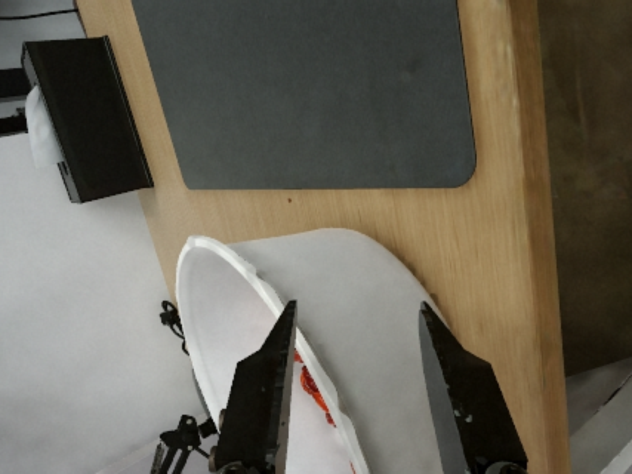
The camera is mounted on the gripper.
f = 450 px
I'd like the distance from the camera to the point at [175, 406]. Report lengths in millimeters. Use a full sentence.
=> The range from the camera to the point at [175, 406] is 823 mm.
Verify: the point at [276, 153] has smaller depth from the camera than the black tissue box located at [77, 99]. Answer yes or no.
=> Yes
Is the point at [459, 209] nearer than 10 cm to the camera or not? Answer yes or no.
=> No
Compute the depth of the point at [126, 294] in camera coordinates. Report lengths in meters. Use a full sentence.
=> The point at [126, 294] is at a depth of 0.757 m.
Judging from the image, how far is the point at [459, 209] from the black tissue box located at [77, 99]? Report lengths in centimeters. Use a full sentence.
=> A straight line from the point at [459, 209] to the black tissue box located at [77, 99] would be 54.7 cm long.
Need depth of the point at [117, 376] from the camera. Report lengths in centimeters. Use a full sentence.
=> The point at [117, 376] is at a depth of 76.2 cm.
